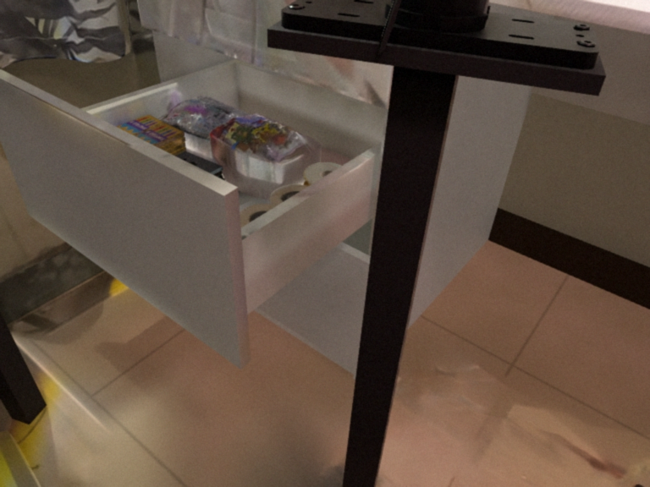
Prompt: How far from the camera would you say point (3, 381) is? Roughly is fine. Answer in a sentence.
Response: From where the picture was taken, point (3, 381) is about 85 cm away.

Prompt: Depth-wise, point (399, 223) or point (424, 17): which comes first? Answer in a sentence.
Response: In the depth comparison of point (399, 223) and point (424, 17), the closer one is point (424, 17).

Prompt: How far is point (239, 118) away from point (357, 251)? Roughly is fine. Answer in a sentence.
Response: The distance from point (239, 118) to point (357, 251) is 29 cm.

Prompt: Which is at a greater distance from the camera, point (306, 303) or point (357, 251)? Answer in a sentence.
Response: As for point (306, 303) and point (357, 251), the farther away is point (306, 303).

